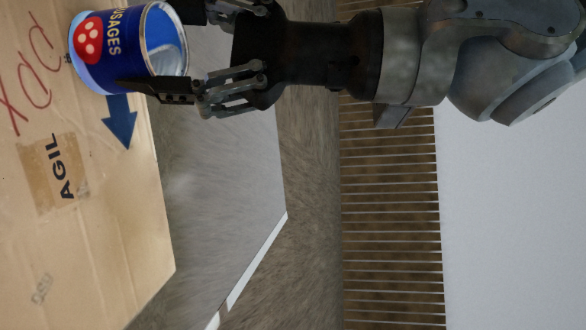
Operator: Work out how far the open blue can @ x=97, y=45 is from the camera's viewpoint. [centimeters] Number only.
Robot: 29.3
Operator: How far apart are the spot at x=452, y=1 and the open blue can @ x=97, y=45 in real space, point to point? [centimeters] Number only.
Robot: 25.2
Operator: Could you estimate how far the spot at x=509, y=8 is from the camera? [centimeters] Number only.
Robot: 26.5
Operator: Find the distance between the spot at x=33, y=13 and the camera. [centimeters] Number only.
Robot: 27.1
